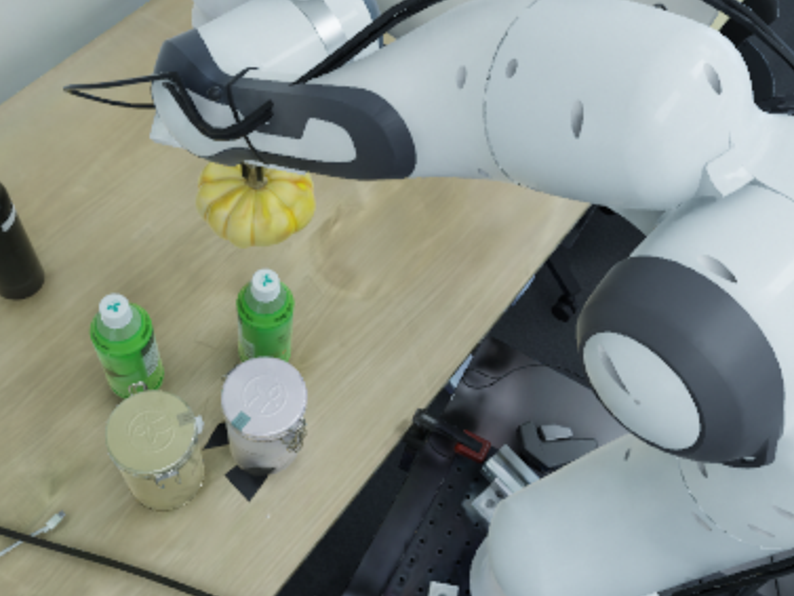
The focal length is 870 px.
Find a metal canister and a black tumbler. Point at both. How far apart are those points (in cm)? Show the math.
Metal canister: at (159, 453), depth ≈ 90.3 cm
Black tumbler: at (3, 251), depth ≈ 101.9 cm
Gap across the image ≈ 30.7 cm
Depth gap = 101.9 − 90.3 = 11.6 cm
Straight-line distance = √(gap across the image² + depth gap²) = √(30.7² + 11.6²) = 32.8 cm
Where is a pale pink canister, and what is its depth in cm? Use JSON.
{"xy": [272, 420], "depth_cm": 94.0}
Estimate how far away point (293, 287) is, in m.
1.20
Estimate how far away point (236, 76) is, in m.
0.57
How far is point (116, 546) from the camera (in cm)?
101.2
